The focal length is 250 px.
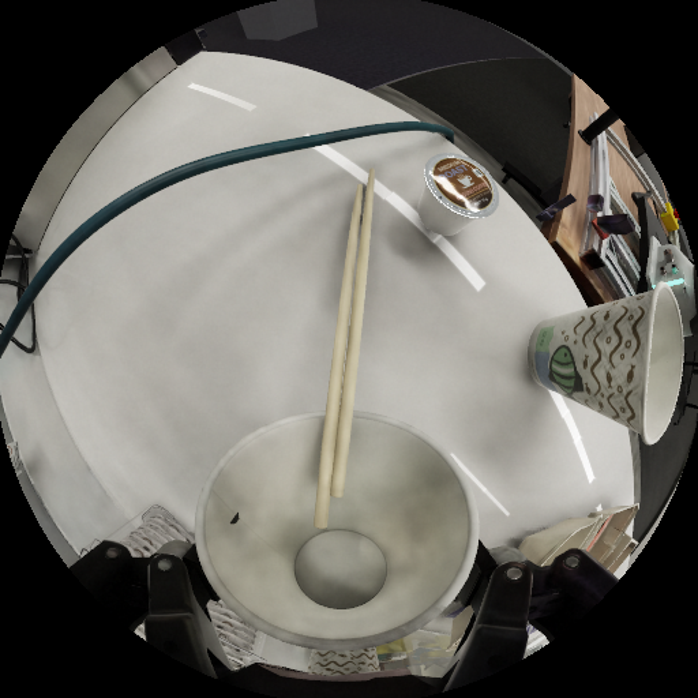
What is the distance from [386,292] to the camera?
0.532ft

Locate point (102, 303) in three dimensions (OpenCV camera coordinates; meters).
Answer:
(-0.267, -0.050, 0.167)

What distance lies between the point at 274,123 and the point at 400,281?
19.8 centimetres

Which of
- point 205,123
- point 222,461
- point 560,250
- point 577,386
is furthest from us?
point 560,250

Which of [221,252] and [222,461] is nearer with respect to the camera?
[222,461]

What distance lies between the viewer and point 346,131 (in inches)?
4.35

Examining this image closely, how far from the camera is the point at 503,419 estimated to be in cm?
16.5

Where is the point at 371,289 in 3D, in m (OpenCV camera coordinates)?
(0.015, -0.040, 0.162)

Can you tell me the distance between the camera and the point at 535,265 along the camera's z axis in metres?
0.158

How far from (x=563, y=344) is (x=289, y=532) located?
0.204m

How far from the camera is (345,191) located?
15.9 cm

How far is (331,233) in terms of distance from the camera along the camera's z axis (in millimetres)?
161

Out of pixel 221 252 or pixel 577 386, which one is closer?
pixel 577 386

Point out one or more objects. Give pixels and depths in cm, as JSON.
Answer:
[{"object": "paper cup", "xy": [371, 597], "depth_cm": 9.3}, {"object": "wooden chopstick", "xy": [357, 297], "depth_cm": 10.9}, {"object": "coffee pod", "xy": [453, 180], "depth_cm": 11.1}]

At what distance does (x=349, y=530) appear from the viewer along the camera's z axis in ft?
0.452

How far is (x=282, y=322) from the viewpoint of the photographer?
164 mm

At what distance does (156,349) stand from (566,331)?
31.5 centimetres

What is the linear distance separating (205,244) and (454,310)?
200 mm
